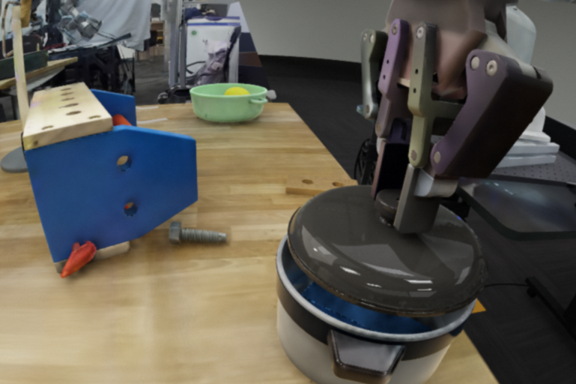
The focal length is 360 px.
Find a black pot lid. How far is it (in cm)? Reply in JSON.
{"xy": [398, 278], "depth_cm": 16.7}
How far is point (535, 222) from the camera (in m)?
0.43
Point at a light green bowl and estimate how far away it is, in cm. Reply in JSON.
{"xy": [225, 109], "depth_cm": 62.3}
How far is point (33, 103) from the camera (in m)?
0.29
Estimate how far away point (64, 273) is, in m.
0.25
